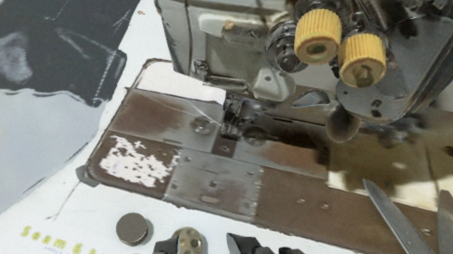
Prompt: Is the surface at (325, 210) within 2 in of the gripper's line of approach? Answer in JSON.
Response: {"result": false}

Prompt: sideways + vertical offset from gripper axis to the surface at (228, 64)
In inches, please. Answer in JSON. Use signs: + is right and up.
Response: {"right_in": 0.8, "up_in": 4.8}

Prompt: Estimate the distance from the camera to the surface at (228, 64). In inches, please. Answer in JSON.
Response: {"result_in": 9.5}

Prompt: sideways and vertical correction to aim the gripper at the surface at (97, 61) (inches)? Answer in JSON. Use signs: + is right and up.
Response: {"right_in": -4.7, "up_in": 6.4}

